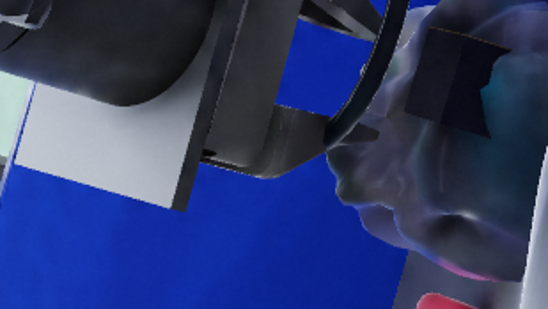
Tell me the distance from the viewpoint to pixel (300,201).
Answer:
1003 mm, roughly.
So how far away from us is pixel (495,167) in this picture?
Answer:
Around 669 mm.
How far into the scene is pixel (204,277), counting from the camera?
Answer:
Roughly 995 mm.
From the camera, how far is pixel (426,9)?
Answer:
I'd say 759 mm.
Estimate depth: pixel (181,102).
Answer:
Depth: 575 mm.
